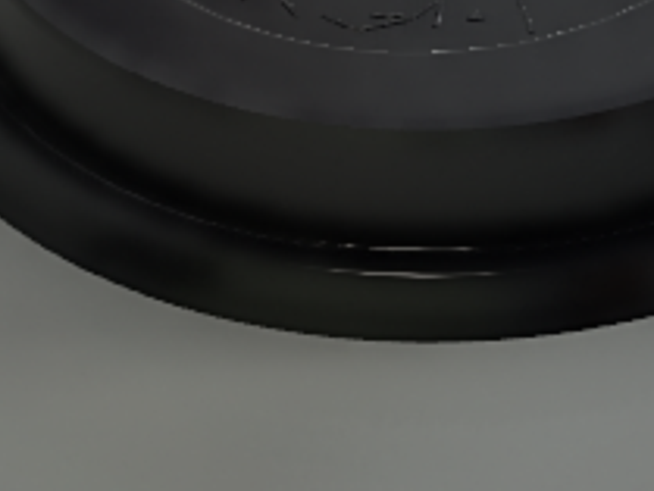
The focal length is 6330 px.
<question>Find the depth of the point at (430, 298). Roughly is fine.</question>
<answer>Along the camera's viewing axis, the point at (430, 298) is 47 cm out.</answer>
<question>How far is the point at (67, 57) from where the picture was taken? Roughly is fine.</question>
<answer>The depth of the point at (67, 57) is 47 cm.</answer>
<question>What depth does the camera see the point at (542, 79) at? Roughly is fine.</question>
<answer>In camera coordinates, the point at (542, 79) has a depth of 47 cm.</answer>
<question>Can you tell how far the point at (136, 142) is from the camera? Roughly is fine.</question>
<answer>Along the camera's viewing axis, the point at (136, 142) is 47 cm out.</answer>
<question>what is distance of the point at (571, 276) to the camera
Roughly is fine.</question>
<answer>Measured from the camera, the point at (571, 276) is 47 cm away.</answer>
<question>Can you tell how far the point at (464, 129) is from the camera? Roughly is fine.</question>
<answer>From the viewpoint of this photo, the point at (464, 129) is 46 cm away.</answer>
